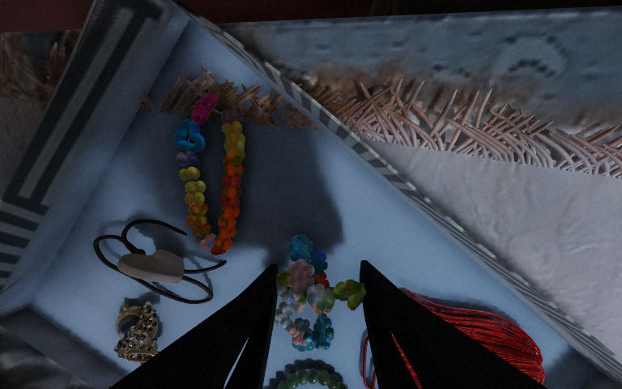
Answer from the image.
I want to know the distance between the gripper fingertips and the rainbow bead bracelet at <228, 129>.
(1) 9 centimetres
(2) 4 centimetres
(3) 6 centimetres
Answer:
(1)
